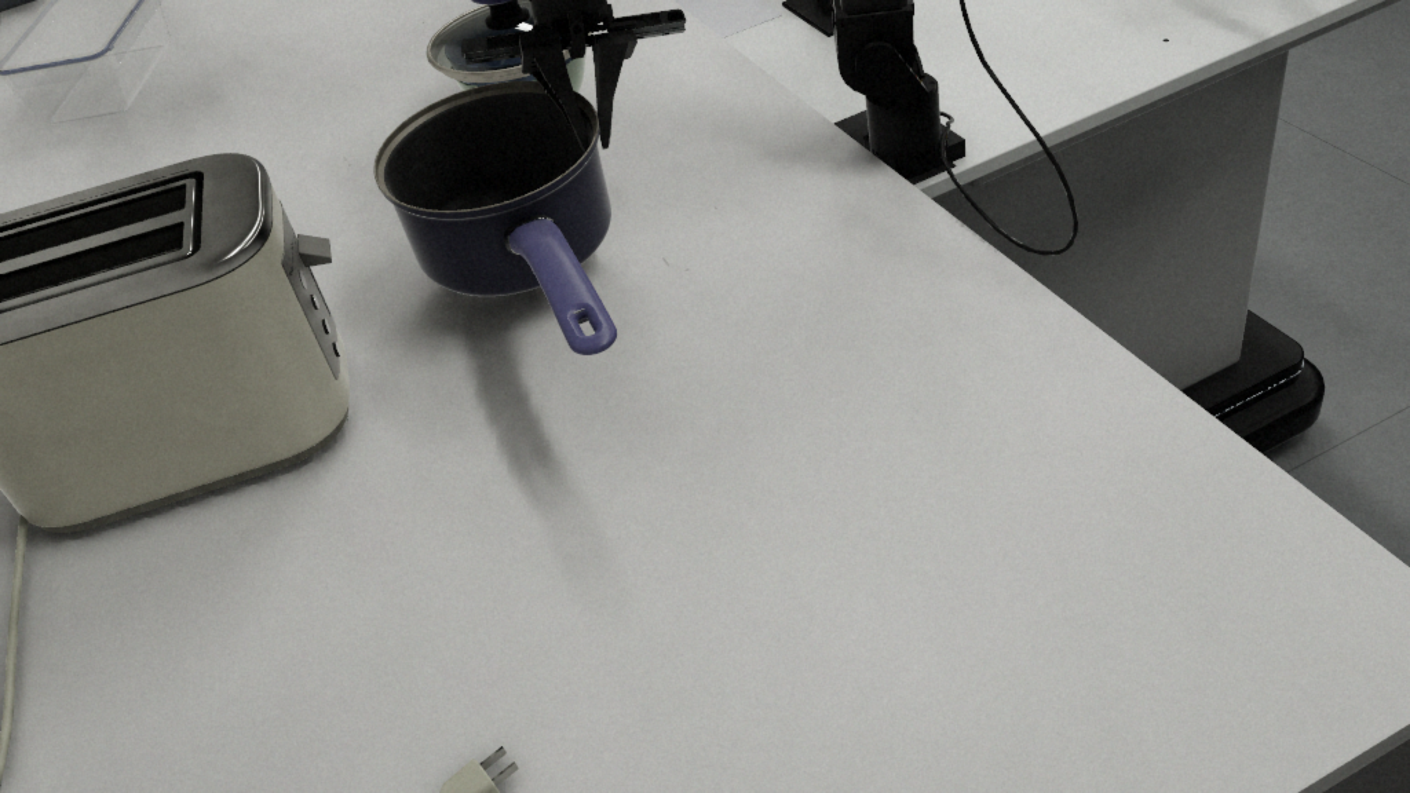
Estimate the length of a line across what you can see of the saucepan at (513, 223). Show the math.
Real span ≈ 15.6 cm
Opposite edges: (407, 239), (611, 209)
Apparent span = √((611 − 407)² + (239 − 209)²) = 206 px
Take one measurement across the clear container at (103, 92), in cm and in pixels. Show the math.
Real span ≈ 18.2 cm
Opposite edges: (30, 112), (167, 46)
Apparent span = √((167 − 30)² + (112 − 46)²) = 152 px
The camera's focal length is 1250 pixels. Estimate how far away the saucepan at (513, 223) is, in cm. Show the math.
Depth = focal length × real span ÷ apparent span = 1250 × 15.6 ÷ 206 = 94.7 cm
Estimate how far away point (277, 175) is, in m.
1.221
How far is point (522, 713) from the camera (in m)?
0.707
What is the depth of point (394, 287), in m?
1.045
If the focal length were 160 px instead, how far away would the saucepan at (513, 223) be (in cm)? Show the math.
Depth = focal length × real span ÷ apparent span = 160 × 15.6 ÷ 206 = 12.1 cm
